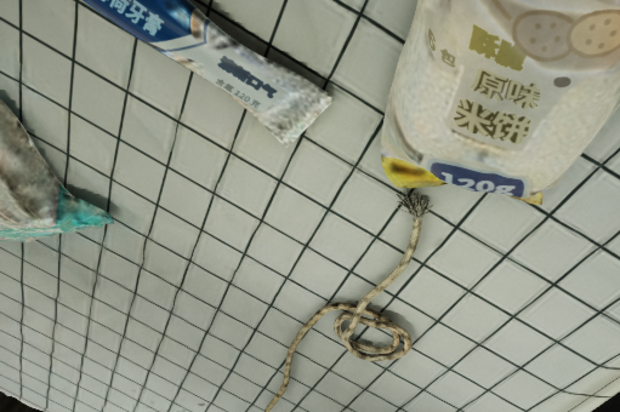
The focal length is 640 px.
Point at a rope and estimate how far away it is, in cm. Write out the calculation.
Position in the image: (354, 319)
Edges: (341, 301), (408, 350)
Apparent size = √((408 - 341)² + (350 - 301)²) = 83 px
True size ≈ 6.8 cm
Distance from the camera = focal length · true size / apparent size = 640 · 6.8 / 83 = 52.4 cm
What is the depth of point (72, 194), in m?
0.524
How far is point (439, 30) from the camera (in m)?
0.280
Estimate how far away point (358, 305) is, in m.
0.484
